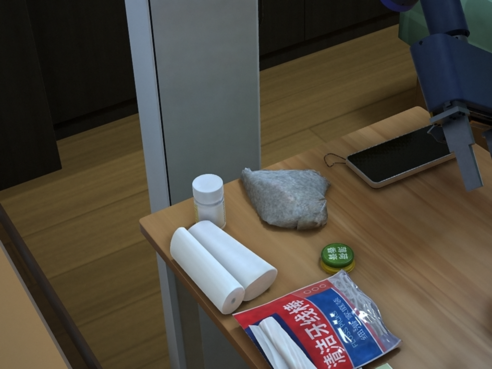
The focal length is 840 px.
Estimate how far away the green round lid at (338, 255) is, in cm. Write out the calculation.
Physical size ≈ 4.0 cm
Opposite edges: (320, 255), (354, 255)
Size in the image = 354 − 320 = 34 px
Distance = focal length × physical size ÷ size in the image = 840 × 4.0 ÷ 34 = 98.8 cm
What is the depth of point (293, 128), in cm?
257.9
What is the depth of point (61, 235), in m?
2.23
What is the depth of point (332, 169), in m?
1.17
